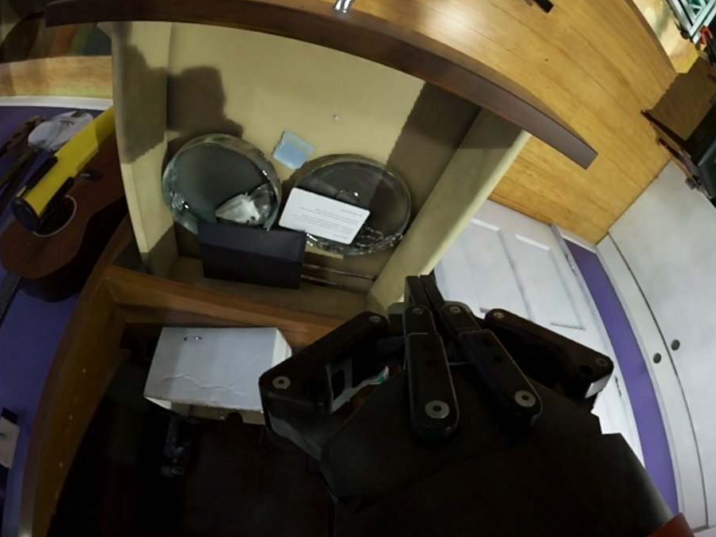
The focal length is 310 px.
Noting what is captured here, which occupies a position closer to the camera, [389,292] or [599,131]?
[389,292]

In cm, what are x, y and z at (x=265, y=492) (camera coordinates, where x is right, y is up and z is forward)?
(-17.0, -41.2, 45.5)

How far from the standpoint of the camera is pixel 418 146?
27.7cm

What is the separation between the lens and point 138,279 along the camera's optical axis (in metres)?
0.248

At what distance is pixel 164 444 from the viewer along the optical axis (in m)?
0.370

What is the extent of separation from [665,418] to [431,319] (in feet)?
6.488

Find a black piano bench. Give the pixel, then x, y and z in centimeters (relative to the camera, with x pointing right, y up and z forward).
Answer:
[691, 148], at (144.2, 51.3, 71.6)

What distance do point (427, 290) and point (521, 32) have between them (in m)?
1.306

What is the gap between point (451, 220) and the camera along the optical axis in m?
0.259

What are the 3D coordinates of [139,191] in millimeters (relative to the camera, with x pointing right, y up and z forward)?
(-197, 69, 229)

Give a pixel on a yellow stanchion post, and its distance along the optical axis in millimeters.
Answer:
[44, 191], 281 millimeters

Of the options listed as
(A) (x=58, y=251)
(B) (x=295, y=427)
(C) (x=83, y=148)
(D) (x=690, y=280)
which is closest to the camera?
(B) (x=295, y=427)

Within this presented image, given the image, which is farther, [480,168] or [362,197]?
[362,197]

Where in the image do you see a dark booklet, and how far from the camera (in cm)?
[251, 260], 35.4 cm

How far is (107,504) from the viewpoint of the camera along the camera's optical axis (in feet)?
0.697

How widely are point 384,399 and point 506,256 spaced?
1.333m

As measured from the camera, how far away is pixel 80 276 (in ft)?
1.551

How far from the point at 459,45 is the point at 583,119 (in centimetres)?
72.6

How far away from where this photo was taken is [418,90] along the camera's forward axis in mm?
233

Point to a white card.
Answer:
(338, 217)

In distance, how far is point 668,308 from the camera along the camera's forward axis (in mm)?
1116
